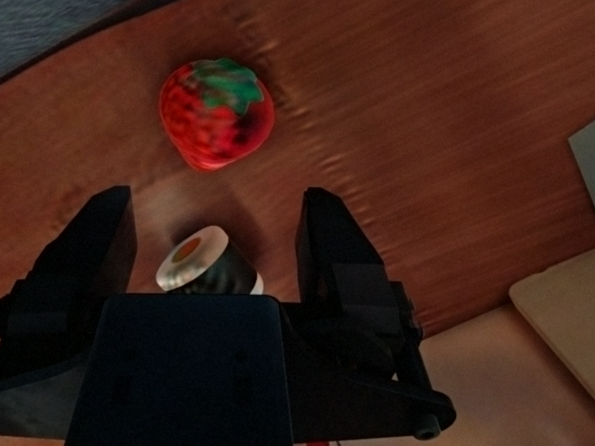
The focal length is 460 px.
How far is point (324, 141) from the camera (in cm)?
20.2
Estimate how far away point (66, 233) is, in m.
0.126
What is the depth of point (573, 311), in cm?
18.1
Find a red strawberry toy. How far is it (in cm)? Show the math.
Location: (212, 107)
Edges: (189, 63), (243, 156)
Size in the image = √((243 − 189)² + (156 − 63)²) = 108 px
Physical size ≈ 4.1 cm
Distance from the camera = focal length × physical size / size in the image = 460 × 4.1 / 108 = 17.5 cm
